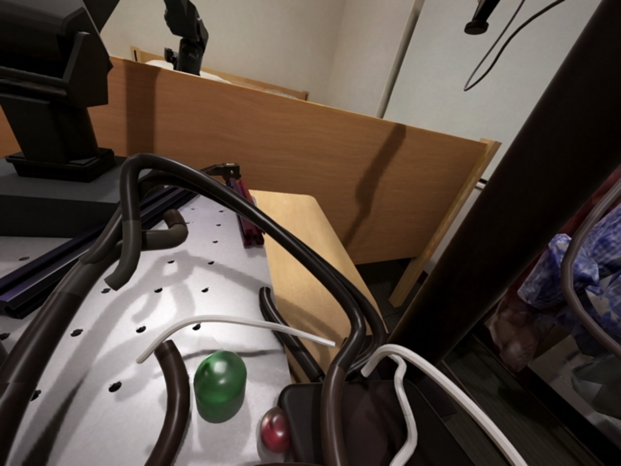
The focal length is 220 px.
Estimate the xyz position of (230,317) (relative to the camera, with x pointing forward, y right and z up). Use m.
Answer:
(0.121, -0.044, -0.046)

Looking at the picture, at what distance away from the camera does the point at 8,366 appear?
0.324 ft

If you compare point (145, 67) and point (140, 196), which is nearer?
point (140, 196)

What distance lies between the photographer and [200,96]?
47.5 centimetres

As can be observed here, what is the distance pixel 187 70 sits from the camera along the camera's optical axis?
620 mm

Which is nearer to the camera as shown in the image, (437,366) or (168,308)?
(168,308)

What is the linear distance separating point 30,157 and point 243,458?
328 mm

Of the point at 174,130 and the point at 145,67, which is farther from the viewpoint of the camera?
the point at 174,130

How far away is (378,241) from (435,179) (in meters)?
0.343

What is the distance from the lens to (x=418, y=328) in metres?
0.145

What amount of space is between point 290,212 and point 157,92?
0.365 meters

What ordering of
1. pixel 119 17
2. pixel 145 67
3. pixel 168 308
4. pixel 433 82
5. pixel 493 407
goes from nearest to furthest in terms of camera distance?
pixel 168 308 → pixel 145 67 → pixel 493 407 → pixel 433 82 → pixel 119 17

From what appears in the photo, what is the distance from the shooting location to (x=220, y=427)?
0.444 feet

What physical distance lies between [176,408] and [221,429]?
1.33 inches

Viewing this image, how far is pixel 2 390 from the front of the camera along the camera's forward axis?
94 mm

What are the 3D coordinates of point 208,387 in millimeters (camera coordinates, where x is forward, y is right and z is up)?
(122, -56, -85)

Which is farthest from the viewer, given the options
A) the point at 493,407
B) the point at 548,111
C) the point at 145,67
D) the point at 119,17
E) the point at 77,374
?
the point at 119,17

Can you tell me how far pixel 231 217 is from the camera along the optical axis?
0.335 meters

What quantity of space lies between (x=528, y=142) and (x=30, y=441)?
27.7 cm

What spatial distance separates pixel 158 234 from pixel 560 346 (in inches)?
60.01

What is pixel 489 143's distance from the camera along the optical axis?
914 millimetres

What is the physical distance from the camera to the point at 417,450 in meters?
0.120

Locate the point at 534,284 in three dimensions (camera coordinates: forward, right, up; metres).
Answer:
(0.723, 0.730, -0.167)
